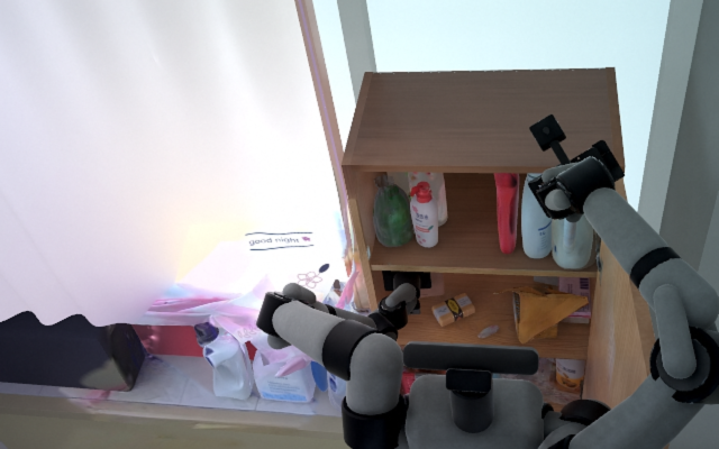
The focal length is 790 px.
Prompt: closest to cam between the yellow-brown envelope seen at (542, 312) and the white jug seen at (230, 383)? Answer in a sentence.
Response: Of the yellow-brown envelope seen at (542, 312) and the white jug seen at (230, 383), the camera is closer to the yellow-brown envelope.

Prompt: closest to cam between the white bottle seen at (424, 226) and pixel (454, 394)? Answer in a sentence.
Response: Of the white bottle seen at (424, 226) and pixel (454, 394), the camera is closer to pixel (454, 394).

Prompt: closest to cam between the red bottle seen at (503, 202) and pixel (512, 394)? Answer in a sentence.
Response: Of the red bottle seen at (503, 202) and pixel (512, 394), the camera is closer to pixel (512, 394).

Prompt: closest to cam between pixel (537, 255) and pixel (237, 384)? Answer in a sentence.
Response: Of pixel (537, 255) and pixel (237, 384), the camera is closer to pixel (537, 255).

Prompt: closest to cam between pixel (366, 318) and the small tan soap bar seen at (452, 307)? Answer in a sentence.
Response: Of pixel (366, 318) and the small tan soap bar seen at (452, 307), the camera is closer to pixel (366, 318).

